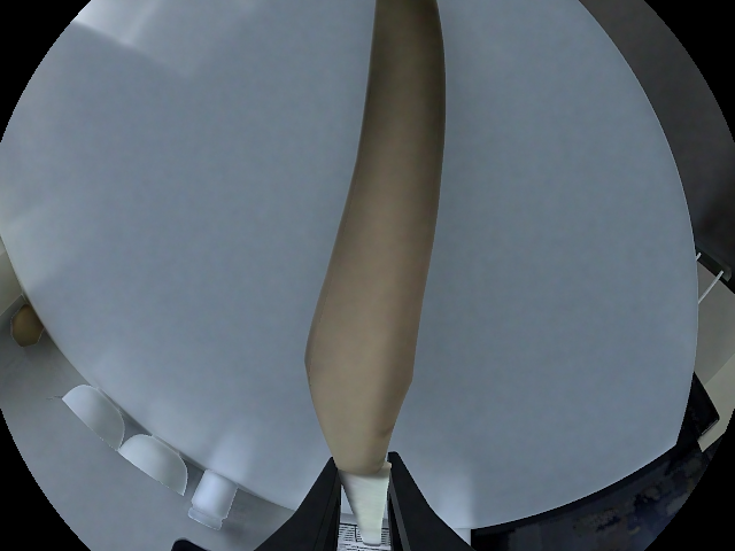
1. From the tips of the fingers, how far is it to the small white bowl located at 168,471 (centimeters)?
35.5
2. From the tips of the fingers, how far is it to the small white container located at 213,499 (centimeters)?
37.0
